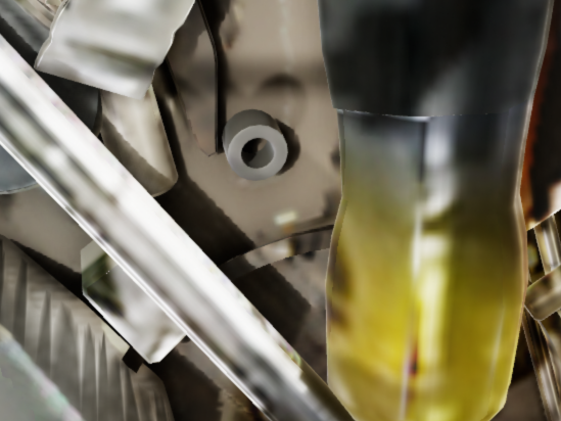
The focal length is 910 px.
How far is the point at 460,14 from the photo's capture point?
0.384ft

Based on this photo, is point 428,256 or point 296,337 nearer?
point 428,256

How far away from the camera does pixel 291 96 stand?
0.154 metres

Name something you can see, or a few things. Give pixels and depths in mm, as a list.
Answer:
- screwdriver (410,6): 116 mm

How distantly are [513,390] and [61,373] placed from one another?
3.63 inches

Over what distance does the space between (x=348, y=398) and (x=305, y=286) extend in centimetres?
3.1

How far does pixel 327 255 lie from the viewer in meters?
0.165

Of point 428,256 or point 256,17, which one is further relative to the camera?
point 256,17

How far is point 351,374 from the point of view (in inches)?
5.46

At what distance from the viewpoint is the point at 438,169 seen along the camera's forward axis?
0.124 metres

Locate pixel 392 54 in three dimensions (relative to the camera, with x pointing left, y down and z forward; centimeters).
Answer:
(-1.5, -2.0, 12.0)

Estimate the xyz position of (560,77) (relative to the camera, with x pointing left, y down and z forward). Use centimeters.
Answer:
(-4.5, -2.2, 14.8)

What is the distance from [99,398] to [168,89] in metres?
0.051

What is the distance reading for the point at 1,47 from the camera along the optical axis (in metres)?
0.128

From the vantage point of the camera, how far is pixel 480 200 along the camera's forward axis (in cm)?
12.7

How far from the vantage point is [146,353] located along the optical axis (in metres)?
0.153

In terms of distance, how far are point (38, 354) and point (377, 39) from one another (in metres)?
0.067

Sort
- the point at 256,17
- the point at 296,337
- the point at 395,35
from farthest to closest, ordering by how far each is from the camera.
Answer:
the point at 296,337 → the point at 256,17 → the point at 395,35
